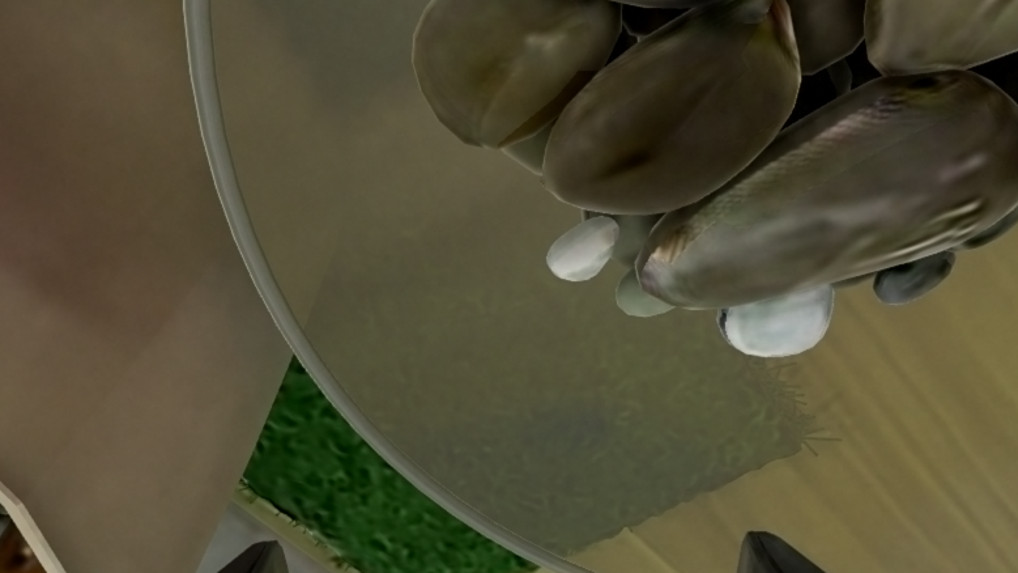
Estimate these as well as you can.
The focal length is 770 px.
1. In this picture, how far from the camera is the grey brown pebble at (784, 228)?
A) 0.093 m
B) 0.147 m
B) 0.147 m
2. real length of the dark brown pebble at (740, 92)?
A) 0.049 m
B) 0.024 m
A) 0.049 m
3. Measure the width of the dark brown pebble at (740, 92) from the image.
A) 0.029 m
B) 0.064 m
A) 0.029 m
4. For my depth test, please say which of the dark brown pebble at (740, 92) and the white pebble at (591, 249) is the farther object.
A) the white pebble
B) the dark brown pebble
A) the white pebble
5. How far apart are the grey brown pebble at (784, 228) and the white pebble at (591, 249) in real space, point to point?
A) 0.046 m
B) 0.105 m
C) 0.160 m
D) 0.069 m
A) 0.046 m
